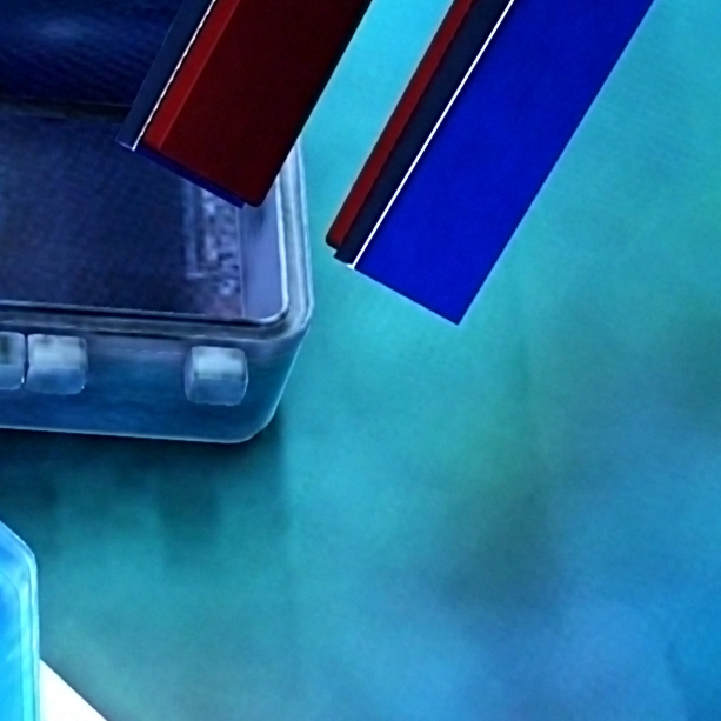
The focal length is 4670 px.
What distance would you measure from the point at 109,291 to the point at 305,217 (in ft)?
0.144

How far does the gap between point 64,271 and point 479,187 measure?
307 millimetres

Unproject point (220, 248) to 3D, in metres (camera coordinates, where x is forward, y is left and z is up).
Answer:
(0.879, 0.026, 0.021)

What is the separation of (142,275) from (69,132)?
3.7 cm

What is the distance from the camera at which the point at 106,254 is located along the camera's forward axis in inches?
34.36

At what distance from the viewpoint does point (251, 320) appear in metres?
0.828

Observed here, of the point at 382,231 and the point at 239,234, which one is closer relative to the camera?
the point at 382,231

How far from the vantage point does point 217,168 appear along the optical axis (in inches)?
23.26

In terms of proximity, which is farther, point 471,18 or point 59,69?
point 59,69

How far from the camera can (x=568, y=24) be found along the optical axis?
56.7 centimetres

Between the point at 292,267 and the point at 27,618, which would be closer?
the point at 27,618

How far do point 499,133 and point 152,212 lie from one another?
32.0 centimetres

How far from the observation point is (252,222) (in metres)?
0.870

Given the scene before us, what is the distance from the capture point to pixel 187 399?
838 mm

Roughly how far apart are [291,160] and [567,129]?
28.4 centimetres

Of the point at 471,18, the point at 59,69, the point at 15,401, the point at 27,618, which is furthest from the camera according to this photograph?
the point at 59,69

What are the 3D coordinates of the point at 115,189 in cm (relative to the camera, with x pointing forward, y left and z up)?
(88.4, 4.6, 3.2)

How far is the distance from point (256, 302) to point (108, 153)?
0.051 metres

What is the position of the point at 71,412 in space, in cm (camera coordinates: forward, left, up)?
(83.9, 5.2, -0.9)

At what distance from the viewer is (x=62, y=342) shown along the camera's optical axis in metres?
0.818

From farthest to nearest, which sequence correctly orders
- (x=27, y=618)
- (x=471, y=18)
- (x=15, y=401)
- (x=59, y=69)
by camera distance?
(x=59, y=69) → (x=15, y=401) → (x=27, y=618) → (x=471, y=18)

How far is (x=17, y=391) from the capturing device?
2.732 ft

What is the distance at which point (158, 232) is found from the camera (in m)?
0.879
